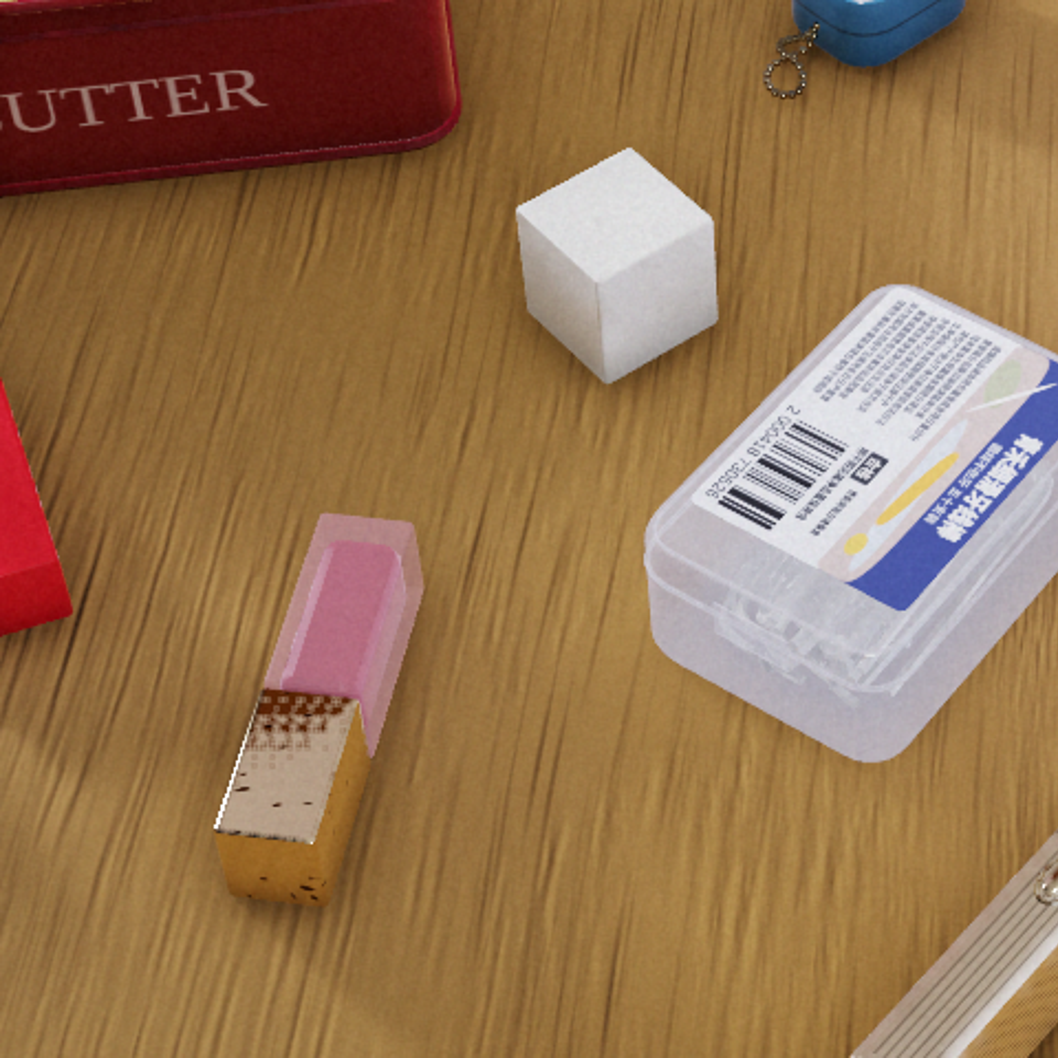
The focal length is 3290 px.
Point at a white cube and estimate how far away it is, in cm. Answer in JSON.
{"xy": [602, 254], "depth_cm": 69.8}
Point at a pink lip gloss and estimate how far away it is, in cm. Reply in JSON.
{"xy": [338, 671], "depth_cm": 63.7}
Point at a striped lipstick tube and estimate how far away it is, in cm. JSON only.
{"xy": [1017, 929], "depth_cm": 58.7}
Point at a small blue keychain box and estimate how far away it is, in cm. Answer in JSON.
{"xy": [851, 36], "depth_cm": 77.5}
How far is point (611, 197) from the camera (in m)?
0.709
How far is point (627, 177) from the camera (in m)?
0.713
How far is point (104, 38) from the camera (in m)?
0.728
